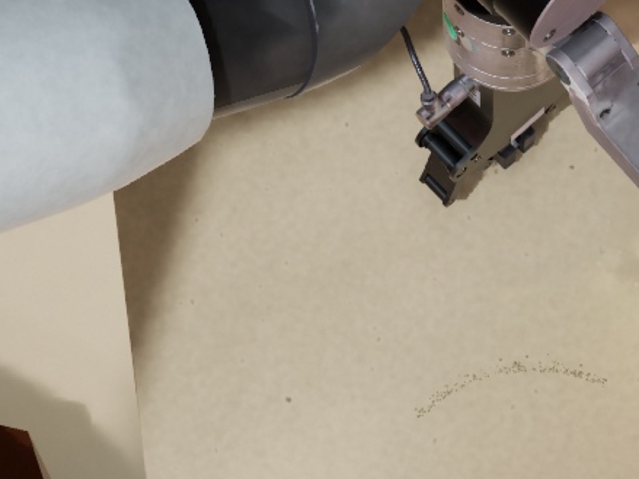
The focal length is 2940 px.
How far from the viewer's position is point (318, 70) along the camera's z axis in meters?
1.048

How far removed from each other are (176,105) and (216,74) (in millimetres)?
30

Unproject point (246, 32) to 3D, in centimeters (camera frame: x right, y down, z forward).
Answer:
(-2.5, -7.2, 102.8)

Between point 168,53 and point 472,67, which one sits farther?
point 472,67

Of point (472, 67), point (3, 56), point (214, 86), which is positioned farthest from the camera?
point (472, 67)

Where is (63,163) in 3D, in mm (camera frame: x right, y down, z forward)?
(-84, -25, 969)

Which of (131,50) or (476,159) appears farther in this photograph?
(476,159)

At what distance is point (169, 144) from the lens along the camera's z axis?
1006 mm

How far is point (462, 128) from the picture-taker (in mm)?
1295

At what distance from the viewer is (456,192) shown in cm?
133.8

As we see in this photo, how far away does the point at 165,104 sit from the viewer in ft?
3.250

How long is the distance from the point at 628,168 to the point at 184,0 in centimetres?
24.9

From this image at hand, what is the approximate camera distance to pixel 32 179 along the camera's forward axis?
96.4 cm

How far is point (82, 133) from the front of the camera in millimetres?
968

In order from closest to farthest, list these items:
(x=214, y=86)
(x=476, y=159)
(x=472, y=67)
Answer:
(x=214, y=86) → (x=472, y=67) → (x=476, y=159)

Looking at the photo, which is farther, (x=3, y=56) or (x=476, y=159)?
(x=476, y=159)

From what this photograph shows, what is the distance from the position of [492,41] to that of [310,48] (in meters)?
0.151

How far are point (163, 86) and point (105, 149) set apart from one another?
1.21 inches

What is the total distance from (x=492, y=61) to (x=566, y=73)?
46 millimetres

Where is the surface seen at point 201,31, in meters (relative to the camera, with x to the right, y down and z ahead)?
(-0.040, -0.071, 1.005)

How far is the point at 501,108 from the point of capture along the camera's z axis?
50.05 inches

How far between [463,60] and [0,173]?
1.023ft

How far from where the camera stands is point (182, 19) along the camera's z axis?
39.39 inches
